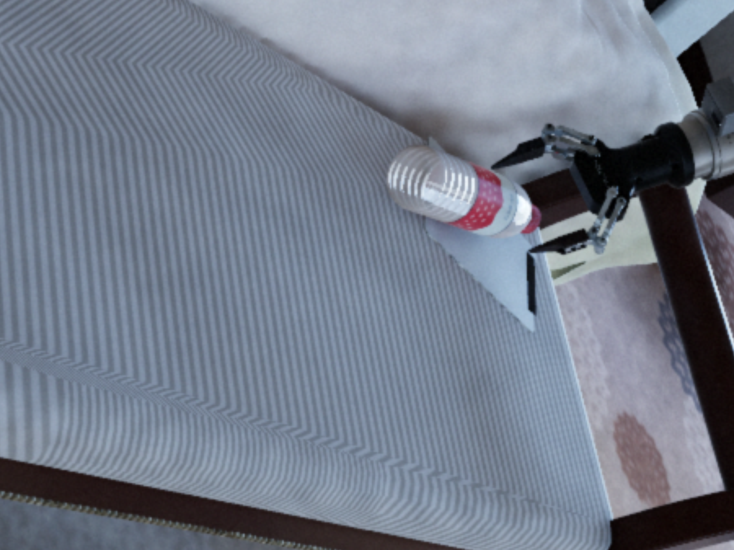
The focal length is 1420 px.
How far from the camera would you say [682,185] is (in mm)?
1480

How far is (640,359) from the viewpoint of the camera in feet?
9.583

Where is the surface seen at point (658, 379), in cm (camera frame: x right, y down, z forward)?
(60.2, 21.6, 295.5)

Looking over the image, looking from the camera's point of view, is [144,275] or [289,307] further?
[289,307]

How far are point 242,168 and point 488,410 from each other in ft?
1.132

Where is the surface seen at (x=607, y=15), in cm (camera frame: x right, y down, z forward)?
(25.7, -27.7, 154.8)

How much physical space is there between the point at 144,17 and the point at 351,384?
1.112ft

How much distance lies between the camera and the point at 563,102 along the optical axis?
1523 mm

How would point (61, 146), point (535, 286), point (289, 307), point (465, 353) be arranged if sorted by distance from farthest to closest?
point (535, 286)
point (465, 353)
point (289, 307)
point (61, 146)

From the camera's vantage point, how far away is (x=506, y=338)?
1.426m

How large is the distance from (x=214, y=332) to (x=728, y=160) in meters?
0.664

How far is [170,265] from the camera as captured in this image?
3.393ft

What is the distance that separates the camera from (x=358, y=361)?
118.4cm

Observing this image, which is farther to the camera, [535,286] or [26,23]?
[535,286]

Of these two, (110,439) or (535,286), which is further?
(535,286)

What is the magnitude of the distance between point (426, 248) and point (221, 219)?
1.017 feet

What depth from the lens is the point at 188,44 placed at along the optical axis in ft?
3.877

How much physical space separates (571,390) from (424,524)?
0.358 m

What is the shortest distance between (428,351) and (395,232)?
0.399 ft

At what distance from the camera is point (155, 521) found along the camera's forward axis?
1.044 meters

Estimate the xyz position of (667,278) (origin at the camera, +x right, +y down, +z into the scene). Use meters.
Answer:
(0.323, 0.004, 1.540)

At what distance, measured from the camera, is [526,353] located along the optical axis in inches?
56.99

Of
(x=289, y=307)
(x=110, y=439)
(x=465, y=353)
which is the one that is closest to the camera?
(x=110, y=439)
